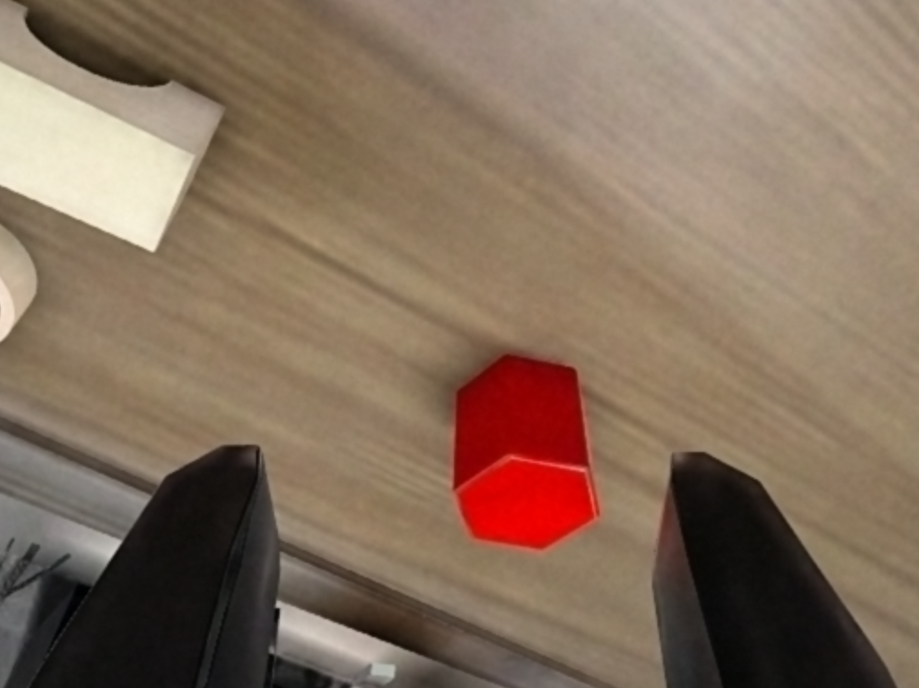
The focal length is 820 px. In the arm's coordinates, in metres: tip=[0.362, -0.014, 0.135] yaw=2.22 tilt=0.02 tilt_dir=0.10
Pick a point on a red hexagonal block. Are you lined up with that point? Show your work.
Red hexagonal block: at (520, 411)
Where the gripper would land: (469, 136)
Gap right in the image ≈ 0.015 m
Gap up in the image ≈ -0.071 m
Image right, in the arm's axes = (cos(yaw), sin(yaw)) = (cos(2.22), sin(2.22)) = (-0.605, 0.797)
Image up, in the arm's axes = (-sin(yaw), cos(yaw)) = (-0.797, -0.605)
Move = gap right × image right + gap up × image up = 0.015 × (-0.605, 0.797) + (-0.071) × (-0.797, -0.605) = (0.048, 0.055) m
Target = tip + move = (0.362, -0.014) + (0.048, 0.055) = (0.410, 0.041) m
Length of the move = √(0.048² + 0.055²) = 0.073 m
Lined up (within 0.02 m)? 0.073 ≥ 0.02, so no
